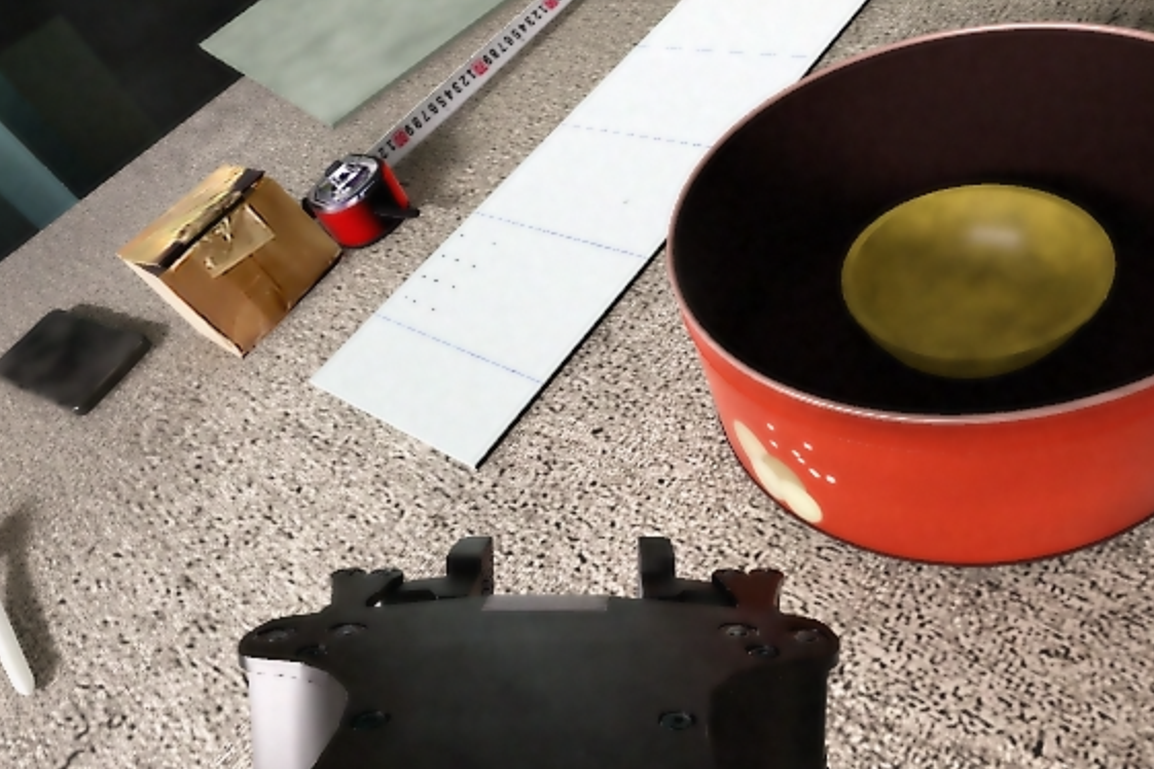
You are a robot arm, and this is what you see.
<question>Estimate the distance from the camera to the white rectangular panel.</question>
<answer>46.9 centimeters, roughly.</answer>
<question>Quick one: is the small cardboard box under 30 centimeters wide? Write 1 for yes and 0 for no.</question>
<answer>1</answer>
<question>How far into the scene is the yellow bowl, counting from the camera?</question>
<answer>Roughly 36.5 centimeters from the viewpoint.</answer>
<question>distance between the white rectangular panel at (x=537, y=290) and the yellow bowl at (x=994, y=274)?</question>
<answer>roughly 24.3 centimeters</answer>
